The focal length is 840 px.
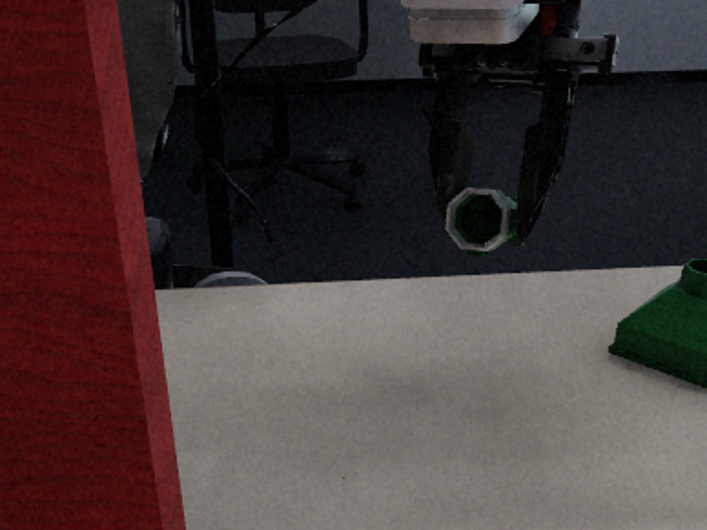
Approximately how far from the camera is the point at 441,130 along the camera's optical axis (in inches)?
15.93

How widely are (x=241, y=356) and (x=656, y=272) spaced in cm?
29.5

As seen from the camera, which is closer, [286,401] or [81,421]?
[81,421]

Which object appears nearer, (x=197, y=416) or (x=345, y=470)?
(x=345, y=470)

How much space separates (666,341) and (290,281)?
1.917 m

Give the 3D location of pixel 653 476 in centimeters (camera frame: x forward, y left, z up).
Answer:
(38.6, -13.8, -9.8)

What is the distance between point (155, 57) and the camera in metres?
0.595

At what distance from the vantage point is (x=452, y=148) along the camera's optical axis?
0.397m

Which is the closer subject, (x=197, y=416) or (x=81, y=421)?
(x=81, y=421)

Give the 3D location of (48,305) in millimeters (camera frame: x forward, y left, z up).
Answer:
(191, 70, -9)

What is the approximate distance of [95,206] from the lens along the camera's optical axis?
0.180 meters

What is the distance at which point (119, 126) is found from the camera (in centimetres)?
18.3

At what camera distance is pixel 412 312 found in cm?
53.3

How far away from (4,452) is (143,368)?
0.046 metres

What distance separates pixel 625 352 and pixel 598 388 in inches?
1.51

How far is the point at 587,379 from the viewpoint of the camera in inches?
18.17

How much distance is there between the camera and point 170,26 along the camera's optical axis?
603 mm
